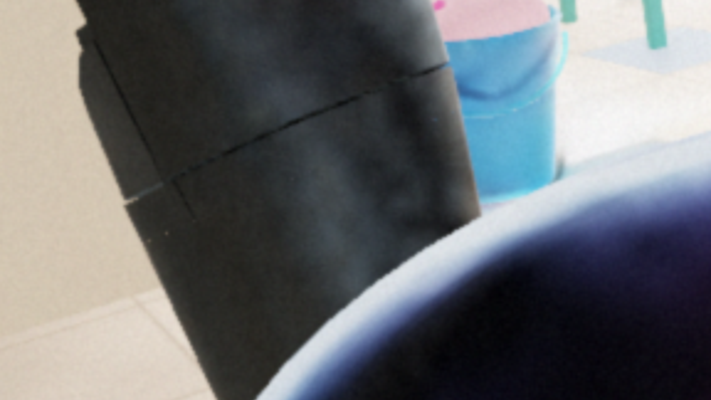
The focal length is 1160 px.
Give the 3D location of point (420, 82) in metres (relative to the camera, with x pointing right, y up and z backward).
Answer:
(0.019, 0.033, -0.331)

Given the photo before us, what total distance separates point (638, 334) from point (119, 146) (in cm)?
17.7

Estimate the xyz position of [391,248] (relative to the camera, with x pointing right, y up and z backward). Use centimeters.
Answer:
(1.0, -1.3, -31.9)

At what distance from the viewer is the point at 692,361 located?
23.6 centimetres

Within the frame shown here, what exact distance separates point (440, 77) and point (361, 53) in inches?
1.27

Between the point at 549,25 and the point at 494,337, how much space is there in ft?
5.104

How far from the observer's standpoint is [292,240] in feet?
1.030

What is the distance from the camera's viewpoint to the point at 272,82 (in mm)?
303

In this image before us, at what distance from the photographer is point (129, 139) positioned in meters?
0.339

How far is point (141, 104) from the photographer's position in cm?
32.6

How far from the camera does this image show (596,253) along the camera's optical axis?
226 mm

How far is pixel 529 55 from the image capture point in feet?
5.584

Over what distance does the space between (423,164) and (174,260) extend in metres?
0.081

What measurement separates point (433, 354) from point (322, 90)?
0.432 feet

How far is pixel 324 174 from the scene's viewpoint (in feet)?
1.011

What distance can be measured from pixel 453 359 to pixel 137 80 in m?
0.162

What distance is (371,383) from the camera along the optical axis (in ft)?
0.574

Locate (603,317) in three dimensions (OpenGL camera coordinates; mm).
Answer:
(49, -23, -224)
